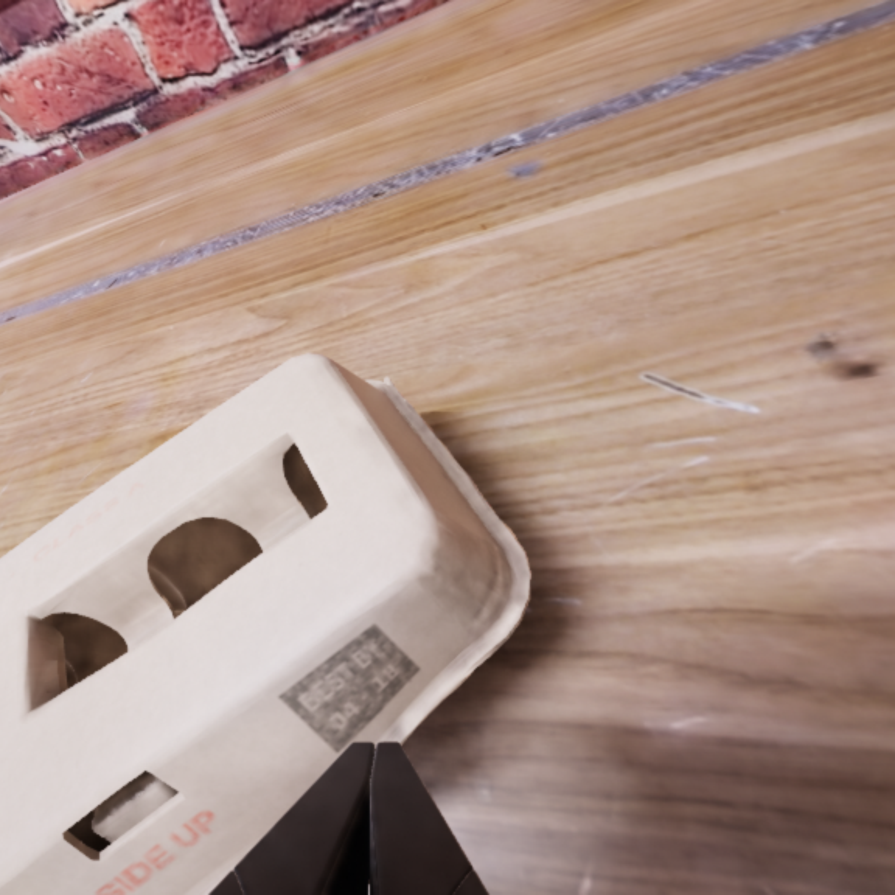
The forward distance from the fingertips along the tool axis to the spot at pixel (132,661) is three centimetres.
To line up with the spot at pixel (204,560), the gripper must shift left.
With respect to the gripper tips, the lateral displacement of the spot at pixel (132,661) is six centimetres left.
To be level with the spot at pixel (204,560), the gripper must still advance ten centimetres.
